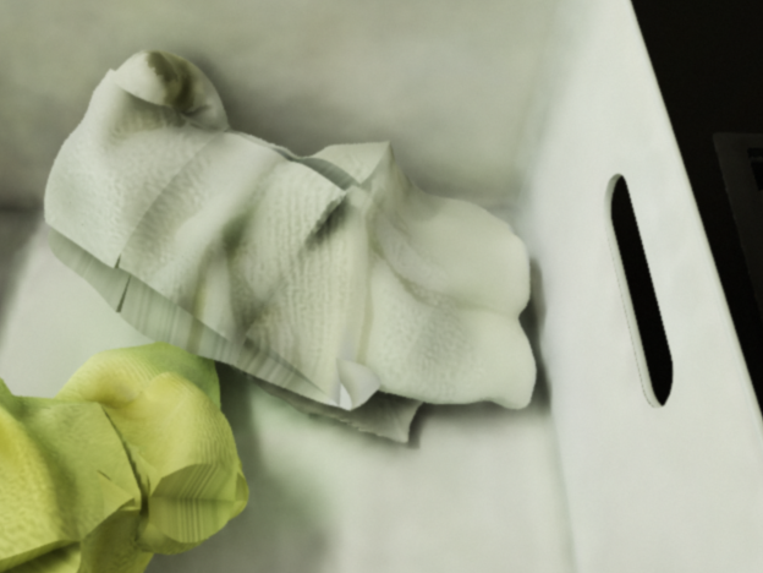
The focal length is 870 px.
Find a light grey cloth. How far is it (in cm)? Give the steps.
Position in the image: (153, 165)
Edges: (65, 139), (535, 368)
Size in the image = √((535 − 65)² + (368 − 139)²) = 523 px
Physical size ≈ 24.1 cm
Distance from the camera = focal length × physical size ÷ size in the image = 870 × 24.1 ÷ 523 = 40.1 cm
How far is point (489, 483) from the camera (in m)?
0.405
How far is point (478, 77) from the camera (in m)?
0.428
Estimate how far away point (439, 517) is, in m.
0.396
